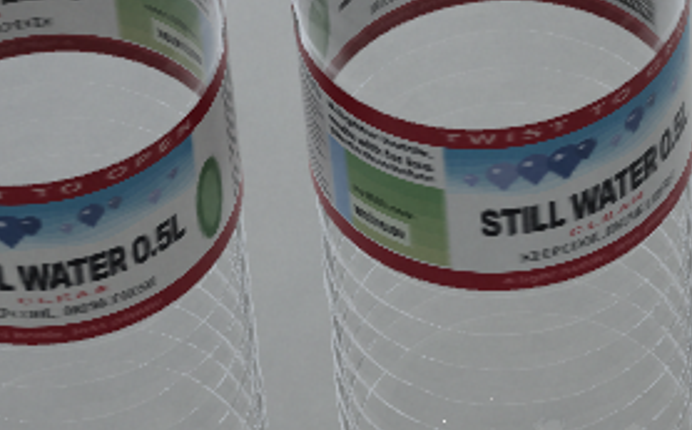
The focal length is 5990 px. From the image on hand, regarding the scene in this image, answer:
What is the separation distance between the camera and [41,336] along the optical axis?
967 millimetres

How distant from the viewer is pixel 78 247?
952 mm

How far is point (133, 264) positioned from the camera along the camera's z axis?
3.150 feet

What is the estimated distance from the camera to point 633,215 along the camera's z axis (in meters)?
0.969

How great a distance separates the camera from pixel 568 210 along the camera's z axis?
37.73 inches

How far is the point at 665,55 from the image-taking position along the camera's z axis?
951 mm

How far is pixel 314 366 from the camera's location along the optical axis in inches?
43.02

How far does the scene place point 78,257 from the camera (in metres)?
0.954
